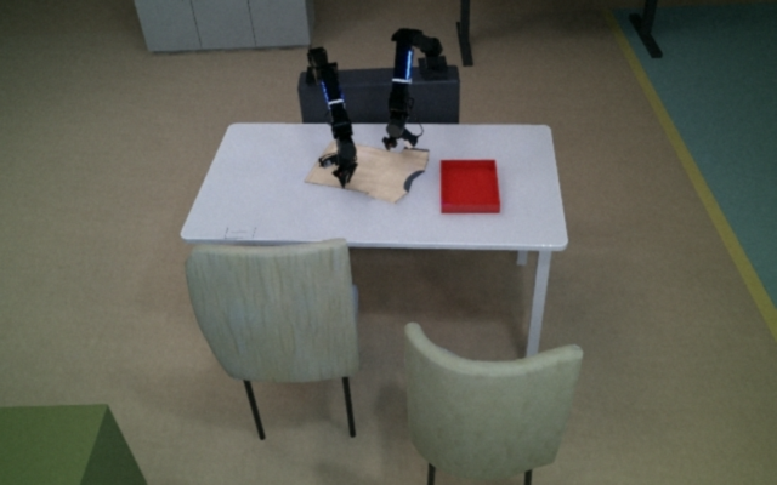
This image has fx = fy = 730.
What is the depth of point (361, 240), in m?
2.592
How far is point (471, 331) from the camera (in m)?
3.224
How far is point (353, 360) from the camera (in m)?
2.448
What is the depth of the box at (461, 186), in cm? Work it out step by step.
Physical size ≈ 22.2 cm
Edge pixels: (441, 186), (498, 186)
Size in pixels = 498 - 441 = 57 px
Depth = focal length * physical size / size in pixels = 730 * 22.2 / 57 = 284.3 cm
